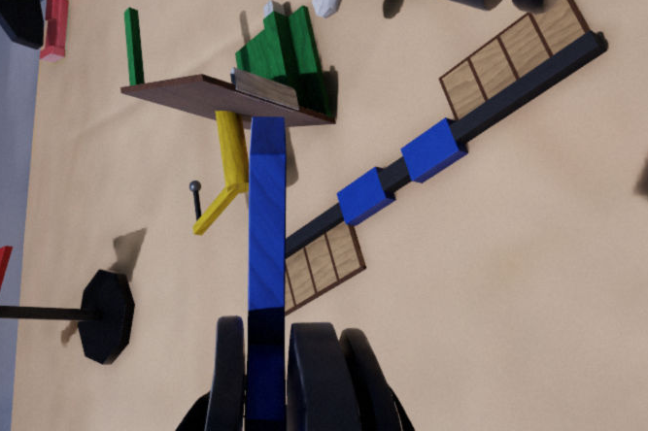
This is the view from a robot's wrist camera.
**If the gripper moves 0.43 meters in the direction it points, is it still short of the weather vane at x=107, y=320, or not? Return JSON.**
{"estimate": false}

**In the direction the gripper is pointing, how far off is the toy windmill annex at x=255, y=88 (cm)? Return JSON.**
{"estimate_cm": 22.5}

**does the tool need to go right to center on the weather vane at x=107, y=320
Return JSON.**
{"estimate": false}

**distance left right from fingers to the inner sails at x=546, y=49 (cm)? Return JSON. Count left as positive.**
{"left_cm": -11.6}

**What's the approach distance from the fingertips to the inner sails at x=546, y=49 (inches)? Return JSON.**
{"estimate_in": 7.6}

